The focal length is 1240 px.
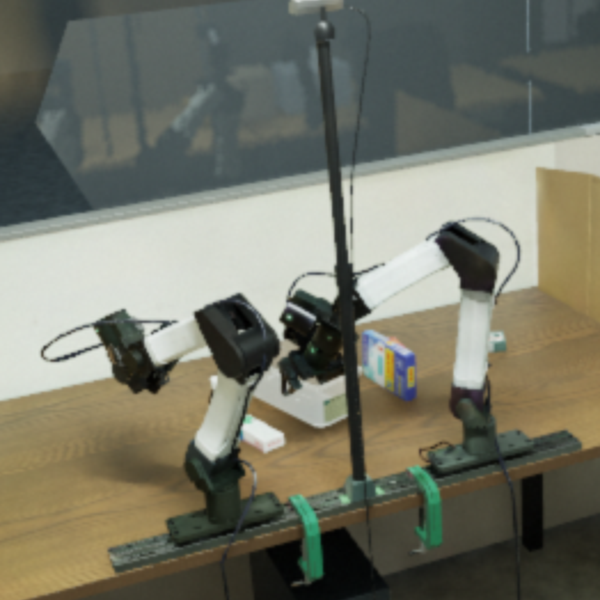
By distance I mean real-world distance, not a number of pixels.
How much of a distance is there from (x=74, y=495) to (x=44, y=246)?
0.609 metres

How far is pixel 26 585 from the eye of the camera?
211.1 centimetres

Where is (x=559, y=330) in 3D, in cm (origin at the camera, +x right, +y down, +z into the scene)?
(61.4, 7.3, 289.8)

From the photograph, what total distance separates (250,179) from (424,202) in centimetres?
43.7

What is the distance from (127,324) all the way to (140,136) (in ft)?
2.207

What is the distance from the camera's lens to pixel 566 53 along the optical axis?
3.027m

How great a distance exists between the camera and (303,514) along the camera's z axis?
2.175 m

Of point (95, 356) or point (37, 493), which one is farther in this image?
point (95, 356)

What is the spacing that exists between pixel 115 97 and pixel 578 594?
1699 mm

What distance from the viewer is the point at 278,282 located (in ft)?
9.618

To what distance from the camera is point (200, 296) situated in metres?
2.877

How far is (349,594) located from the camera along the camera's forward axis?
100.09 inches

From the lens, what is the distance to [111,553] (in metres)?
2.146

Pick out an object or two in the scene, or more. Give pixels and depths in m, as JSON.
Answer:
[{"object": "blue box", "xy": [399, 372], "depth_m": 2.618}]

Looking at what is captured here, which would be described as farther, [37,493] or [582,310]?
[582,310]

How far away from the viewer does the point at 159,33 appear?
268.4 centimetres

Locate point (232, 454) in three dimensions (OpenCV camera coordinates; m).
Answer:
(-0.115, 0.263, 2.121)

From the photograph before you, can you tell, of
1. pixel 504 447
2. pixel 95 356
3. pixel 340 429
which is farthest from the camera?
pixel 95 356
